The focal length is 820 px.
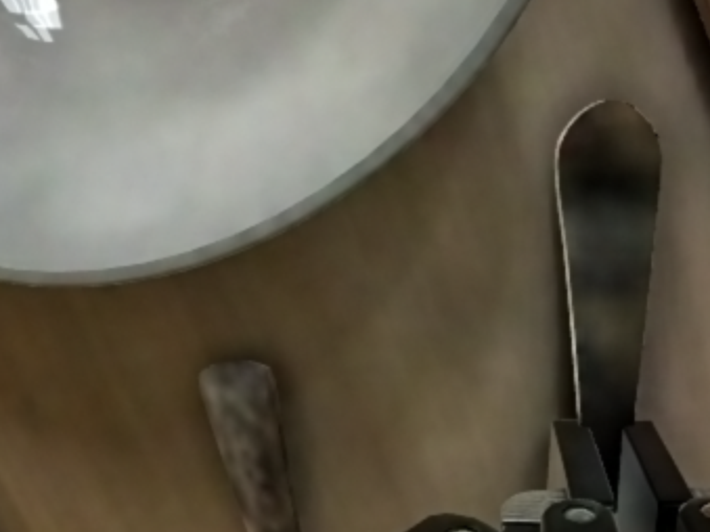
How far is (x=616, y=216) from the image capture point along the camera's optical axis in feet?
0.496

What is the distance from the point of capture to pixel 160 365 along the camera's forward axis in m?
0.174

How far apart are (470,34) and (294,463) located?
0.106 metres

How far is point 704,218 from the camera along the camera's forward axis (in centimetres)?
15.4

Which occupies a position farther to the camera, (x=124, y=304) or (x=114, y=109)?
(x=124, y=304)

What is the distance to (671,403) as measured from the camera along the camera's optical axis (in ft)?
0.536

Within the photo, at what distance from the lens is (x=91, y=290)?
0.172 m

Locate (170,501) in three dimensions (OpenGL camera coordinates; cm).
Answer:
(-4.3, -5.3, -18.1)

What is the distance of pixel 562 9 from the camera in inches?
5.87

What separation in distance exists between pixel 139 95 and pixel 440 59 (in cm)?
6.3

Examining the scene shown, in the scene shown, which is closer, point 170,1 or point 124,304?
point 170,1

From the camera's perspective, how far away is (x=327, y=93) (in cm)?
12.3

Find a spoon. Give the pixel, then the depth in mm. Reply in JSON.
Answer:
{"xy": [241, 384], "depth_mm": 168}

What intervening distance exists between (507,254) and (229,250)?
0.224 ft

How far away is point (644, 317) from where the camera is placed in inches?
5.95

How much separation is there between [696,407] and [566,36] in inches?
3.23

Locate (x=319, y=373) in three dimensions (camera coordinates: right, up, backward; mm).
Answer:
(-8, -22, -170)
